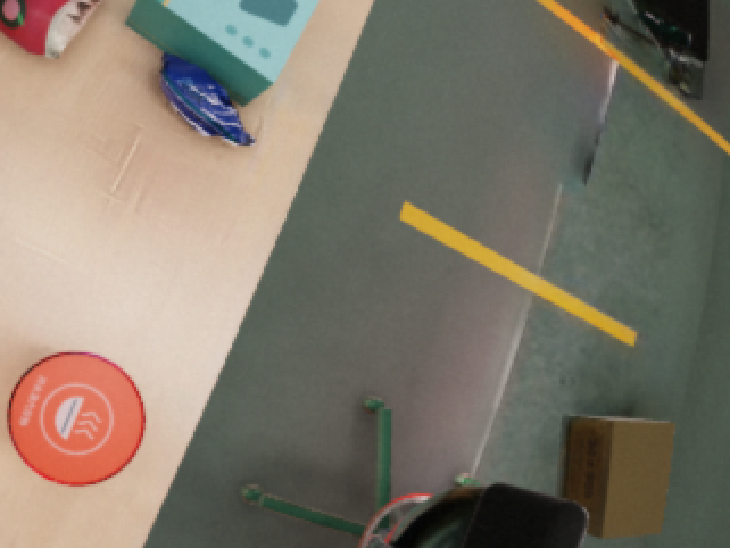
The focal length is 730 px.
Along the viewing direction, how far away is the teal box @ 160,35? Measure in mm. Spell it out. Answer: Six hundred sixty millimetres.
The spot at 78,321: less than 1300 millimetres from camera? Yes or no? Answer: Yes.
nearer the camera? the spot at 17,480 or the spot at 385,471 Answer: The spot at 17,480.
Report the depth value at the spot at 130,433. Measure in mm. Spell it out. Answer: Five hundred sixty-one millimetres.
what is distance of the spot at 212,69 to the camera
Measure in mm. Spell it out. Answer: Six hundred seventy-nine millimetres.
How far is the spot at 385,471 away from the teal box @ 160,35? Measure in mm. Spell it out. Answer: One thousand sixty-five millimetres.
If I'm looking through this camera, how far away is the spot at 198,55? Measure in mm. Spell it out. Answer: Six hundred sixty-five millimetres.
